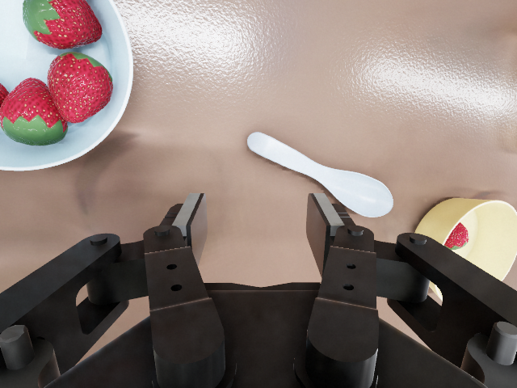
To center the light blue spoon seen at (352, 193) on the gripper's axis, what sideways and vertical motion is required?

Right 92 millimeters, then down 47 millimeters.

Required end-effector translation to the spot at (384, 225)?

Right 134 millimeters, then down 89 millimeters, then forward 177 millimeters.

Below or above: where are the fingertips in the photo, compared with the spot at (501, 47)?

Below.

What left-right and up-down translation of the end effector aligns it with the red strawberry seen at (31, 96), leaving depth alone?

Left 124 millimeters, then up 48 millimeters.

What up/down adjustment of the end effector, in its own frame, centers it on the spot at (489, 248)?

Down 129 millimeters.

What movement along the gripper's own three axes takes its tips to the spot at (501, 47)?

Right 247 millimeters, then up 83 millimeters, then forward 224 millimeters.

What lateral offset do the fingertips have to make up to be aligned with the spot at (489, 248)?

Right 267 millimeters.

